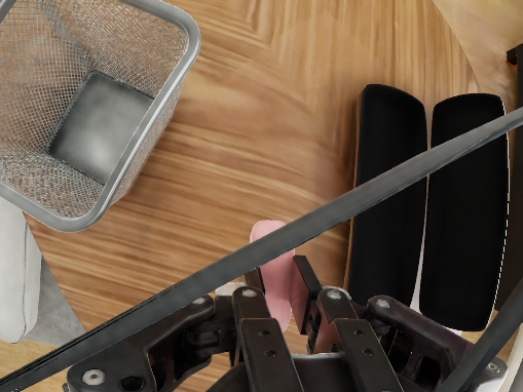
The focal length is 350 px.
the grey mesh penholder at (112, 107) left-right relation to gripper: left
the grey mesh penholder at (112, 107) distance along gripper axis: 8.7 cm
